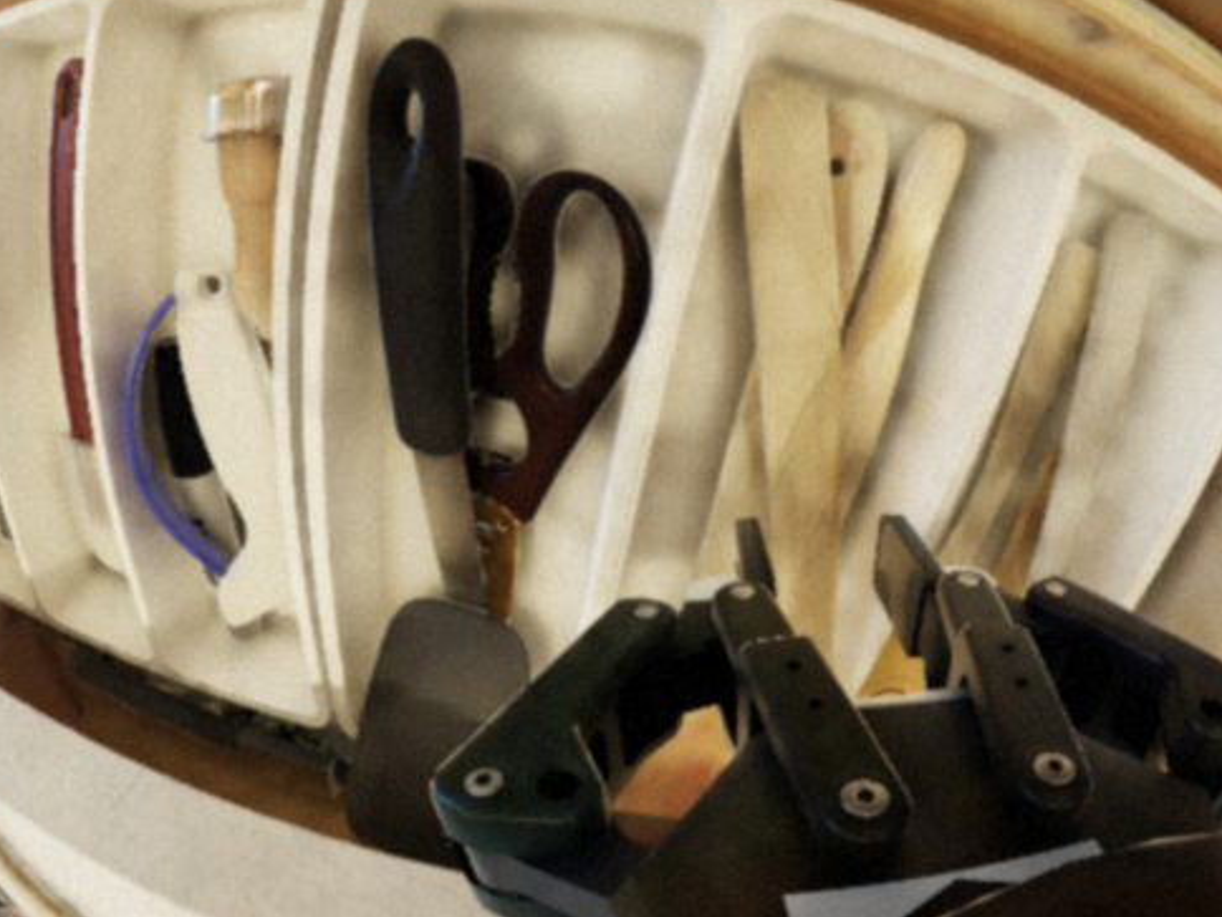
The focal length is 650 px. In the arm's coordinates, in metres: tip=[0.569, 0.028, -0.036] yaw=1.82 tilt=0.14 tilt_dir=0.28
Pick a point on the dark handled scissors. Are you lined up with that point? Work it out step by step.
Dark handled scissors: at (513, 486)
Spot straight below the gripper: (803, 504)
Error right in the image ≈ -0.090 m
Error up in the image ≈ 0.002 m
Image right, in the arm's axes = (cos(yaw), sin(yaw)) = (cos(1.82), sin(1.82)) = (-0.247, 0.969)
Image up, in the arm's axes = (-sin(yaw), cos(yaw)) = (-0.969, -0.247)
Move = error right × image right + error up × image up = -0.090 × (-0.247, 0.969) + 0.002 × (-0.969, -0.247) = (0.020, -0.088) m
New position = tip + move = (0.569, 0.028) + (0.020, -0.088) = (0.589, -0.060) m
Length of the move = √(0.020² + (-0.088)²) = 0.090 m
Lined up (within 0.02 m)? 0.090 ≥ 0.02, so no
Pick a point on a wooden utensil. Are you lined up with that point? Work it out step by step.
Wooden utensil: at (1061, 339)
Spot straight below the gripper: (803, 504)
Error right in the image ≈ 0.093 m
Error up in the image ≈ 0.045 m
Image right, in the arm's axes = (cos(yaw), sin(yaw)) = (cos(1.82), sin(1.82)) = (-0.247, 0.969)
Image up, in the arm's axes = (-sin(yaw), cos(yaw)) = (-0.969, -0.247)
Move = error right × image right + error up × image up = 0.093 × (-0.247, 0.969) + 0.045 × (-0.969, -0.247) = (-0.067, 0.079) m
New position = tip + move = (0.569, 0.028) + (-0.067, 0.079) = (0.502, 0.107) m
Length of the move = √((-0.067)² + 0.079²) = 0.104 m
Lined up (within 0.02 m)? 0.104 ≥ 0.02, so no
